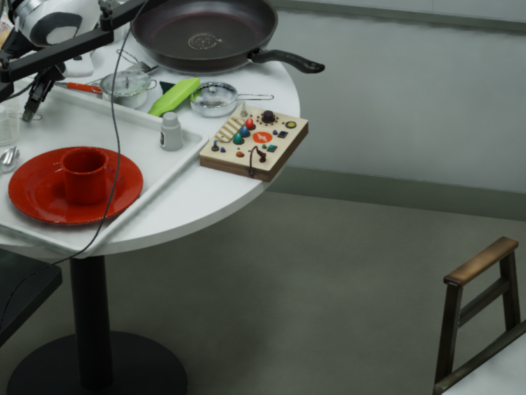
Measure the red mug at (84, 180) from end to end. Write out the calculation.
Physical size ≈ 11.4 cm
Opposite edges: (84, 147), (84, 206)
Size in pixels = 206 - 147 = 59 px
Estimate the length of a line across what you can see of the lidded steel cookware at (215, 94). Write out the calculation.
Physical size ≈ 9.4 cm
Opposite edges: (190, 94), (236, 94)
Size in pixels = 236 - 190 = 46 px
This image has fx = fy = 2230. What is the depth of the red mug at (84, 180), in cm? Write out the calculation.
Depth = focal length × physical size / size in pixels = 2230 × 11.4 / 59 = 430.9 cm
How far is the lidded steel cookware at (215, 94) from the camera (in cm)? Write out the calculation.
Depth = focal length × physical size / size in pixels = 2230 × 9.4 / 46 = 455.7 cm
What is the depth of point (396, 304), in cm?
512.3
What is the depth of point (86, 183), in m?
4.190
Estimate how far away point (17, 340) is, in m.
5.066
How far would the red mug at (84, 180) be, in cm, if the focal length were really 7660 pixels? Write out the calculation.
Depth = focal length × physical size / size in pixels = 7660 × 11.4 / 59 = 1480.1 cm
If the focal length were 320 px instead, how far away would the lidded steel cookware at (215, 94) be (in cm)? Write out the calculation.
Depth = focal length × physical size / size in pixels = 320 × 9.4 / 46 = 65.4 cm
